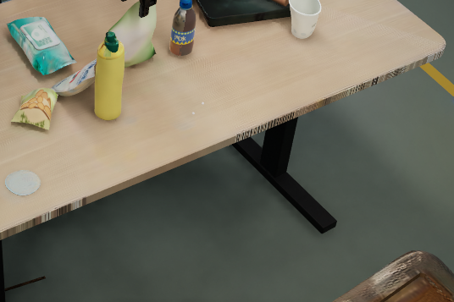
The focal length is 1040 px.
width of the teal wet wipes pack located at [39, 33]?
about 9 cm
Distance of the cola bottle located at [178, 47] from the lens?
about 256 cm
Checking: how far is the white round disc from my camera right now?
about 224 cm
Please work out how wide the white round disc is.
about 8 cm
